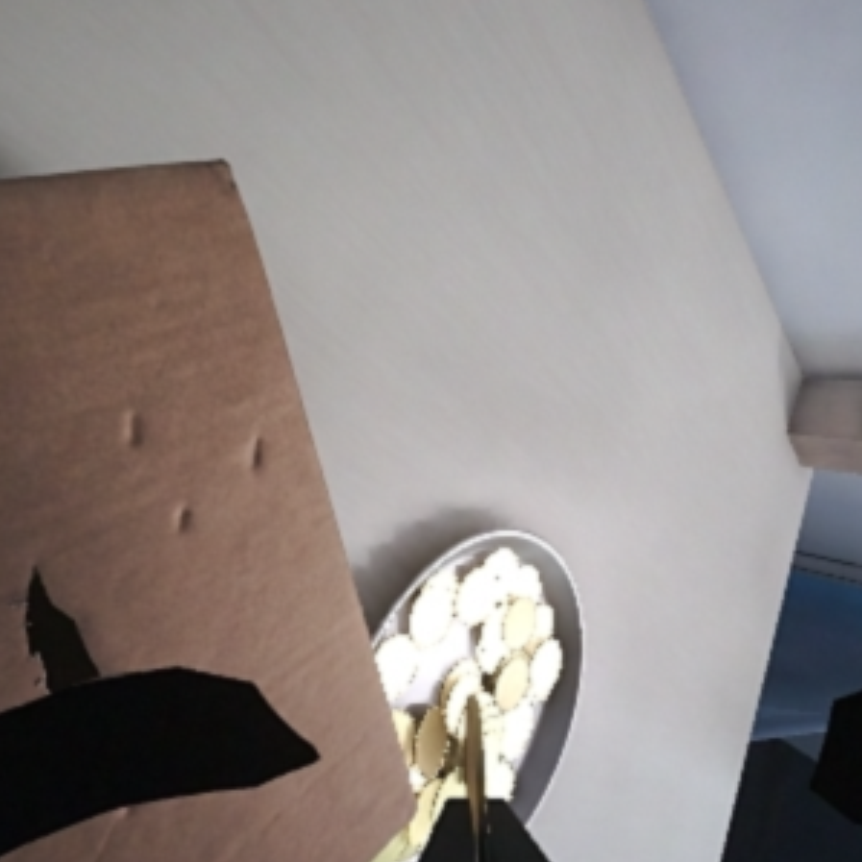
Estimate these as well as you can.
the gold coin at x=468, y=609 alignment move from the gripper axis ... Right 1in and down 3in.
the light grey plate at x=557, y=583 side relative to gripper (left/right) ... Right.
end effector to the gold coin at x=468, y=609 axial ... 9in.
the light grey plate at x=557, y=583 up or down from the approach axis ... Down.
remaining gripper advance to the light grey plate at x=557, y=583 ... 11in.
